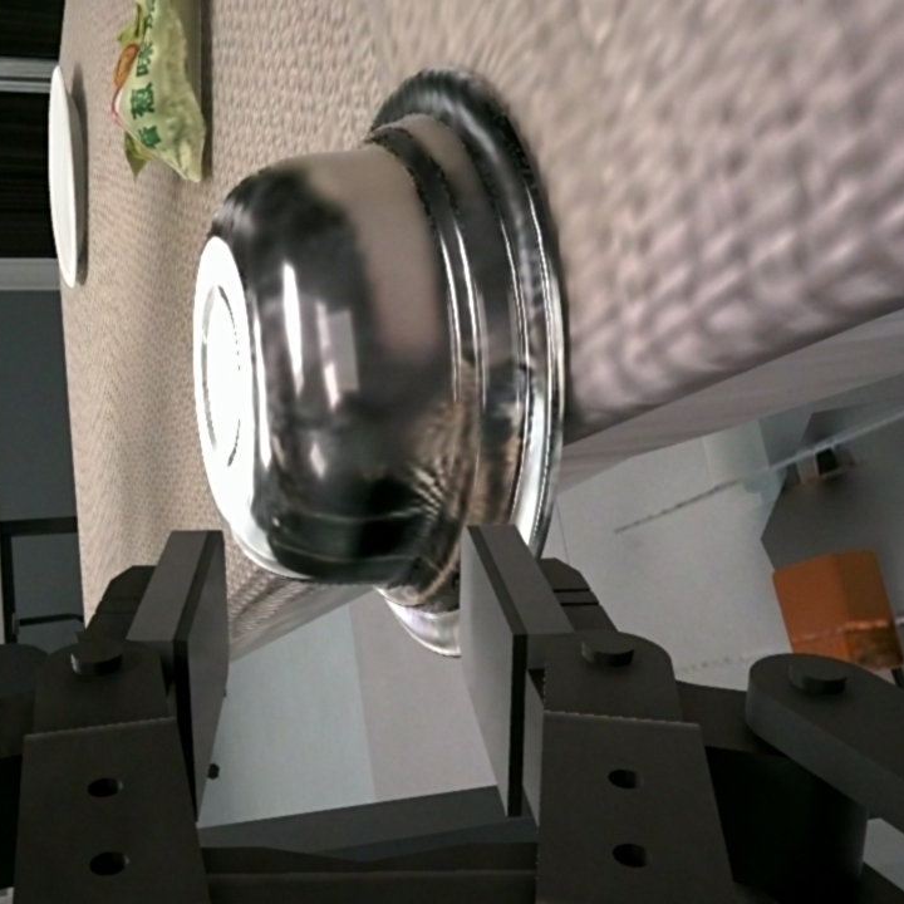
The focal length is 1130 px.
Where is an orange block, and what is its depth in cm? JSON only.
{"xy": [812, 610], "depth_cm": 105.6}
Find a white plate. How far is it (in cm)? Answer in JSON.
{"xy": [63, 175], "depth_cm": 101.5}
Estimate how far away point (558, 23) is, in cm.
19.8
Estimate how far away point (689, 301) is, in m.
0.166
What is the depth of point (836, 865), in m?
0.105
